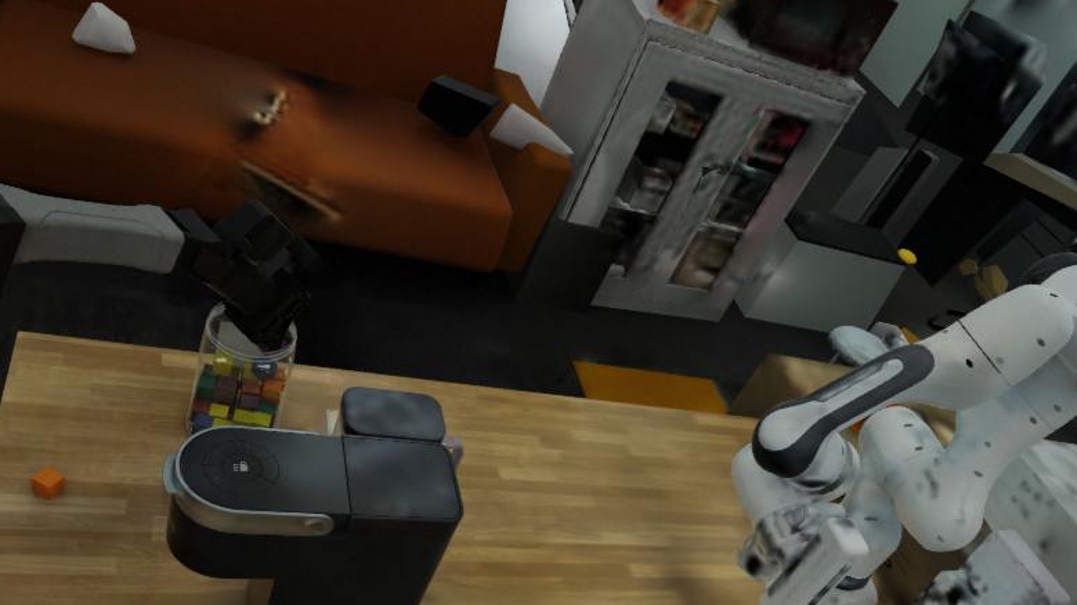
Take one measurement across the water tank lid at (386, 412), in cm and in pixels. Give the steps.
Physical span ≈ 12.2 cm
Endpoints: (341, 409), (443, 418)
Span in the image = √((443 - 341)² + (418 - 409)²) = 102 px
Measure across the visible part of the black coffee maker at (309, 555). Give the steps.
Physical span ≈ 28.3 cm
Endpoints: (167, 543), (438, 566)
Span in the image = √((438 - 167)² + (566 - 543)²) = 272 px
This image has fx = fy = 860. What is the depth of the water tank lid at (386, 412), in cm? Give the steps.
Distance = focal length × physical span / span in the image = 860 × 12.2 / 102 = 102.9 cm
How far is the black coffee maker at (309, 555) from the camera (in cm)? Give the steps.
Distance = focal length × physical span / span in the image = 860 × 28.3 / 272 = 89.5 cm
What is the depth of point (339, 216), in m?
2.61
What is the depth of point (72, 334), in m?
2.27
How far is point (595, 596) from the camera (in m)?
1.36
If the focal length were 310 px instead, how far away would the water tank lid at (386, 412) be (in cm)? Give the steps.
Distance = focal length × physical span / span in the image = 310 × 12.2 / 102 = 37.1 cm
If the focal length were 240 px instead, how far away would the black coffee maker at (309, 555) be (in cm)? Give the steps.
Distance = focal length × physical span / span in the image = 240 × 28.3 / 272 = 25.0 cm
